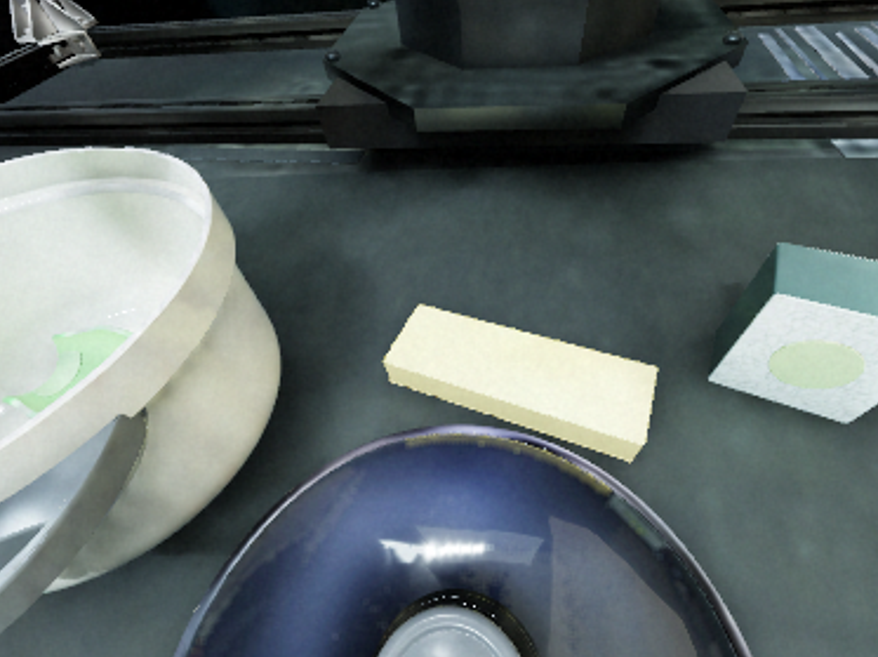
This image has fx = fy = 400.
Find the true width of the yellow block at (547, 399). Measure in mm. ~28 mm
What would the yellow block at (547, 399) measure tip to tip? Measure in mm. ~76 mm
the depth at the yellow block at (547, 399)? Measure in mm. ~110 mm
